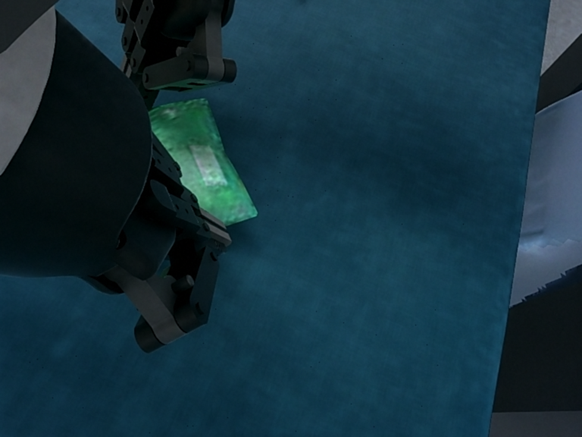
**If you stretched a string from point (x=243, y=228) straight to point (x=100, y=92), how long would it be?
(1) 8.3 inches
(2) 16.3 inches**
(1)

**what depth is point (x=451, y=190) at
(1) 14.2 inches
(2) 23.5 inches**
(1)

**Checking: how far is point (x=243, y=228) from my camera right now?
(1) 22.4 inches
(2) 40.5 inches
(3) 12.4 inches
(4) 6.8 inches**
(3)

**Estimate depth: point (x=41, y=114).
(1) 7.0 inches
(2) 14.1 inches
(3) 3.5 inches
(4) 1.7 inches**
(3)

**How far away from the viewer does point (x=100, y=92) sit?
(1) 4.2 inches
(2) 7.2 inches**
(1)

**I'd like the distance from the camera to point (x=213, y=102).
(1) 28.6 inches
(2) 14.1 inches**
(2)

